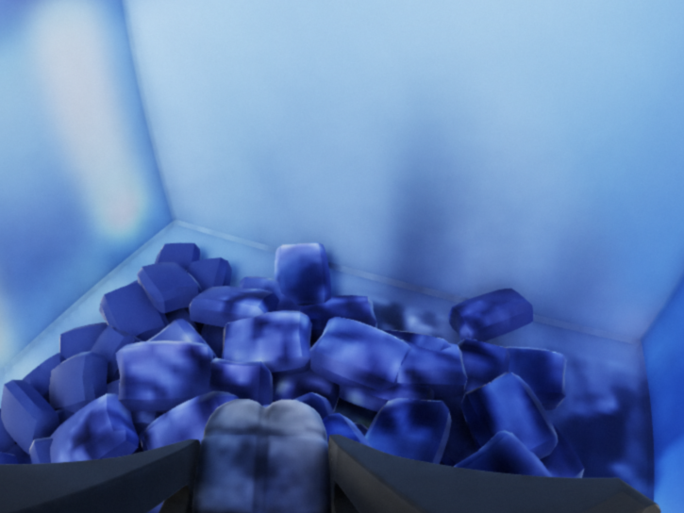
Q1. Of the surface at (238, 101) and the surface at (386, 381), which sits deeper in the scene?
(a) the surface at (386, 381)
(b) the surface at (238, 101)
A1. b

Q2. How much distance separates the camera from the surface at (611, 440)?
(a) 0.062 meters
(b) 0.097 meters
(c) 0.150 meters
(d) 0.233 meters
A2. c

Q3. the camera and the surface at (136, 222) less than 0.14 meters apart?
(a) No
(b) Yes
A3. a

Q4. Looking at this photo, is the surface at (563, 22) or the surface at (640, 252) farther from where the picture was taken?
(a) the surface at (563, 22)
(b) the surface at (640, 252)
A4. b

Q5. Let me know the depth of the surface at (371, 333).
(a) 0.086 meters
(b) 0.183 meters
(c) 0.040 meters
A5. b

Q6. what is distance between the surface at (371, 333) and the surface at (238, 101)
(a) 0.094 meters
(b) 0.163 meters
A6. b

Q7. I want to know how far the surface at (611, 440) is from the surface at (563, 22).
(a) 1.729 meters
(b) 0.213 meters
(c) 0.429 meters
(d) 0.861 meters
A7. b

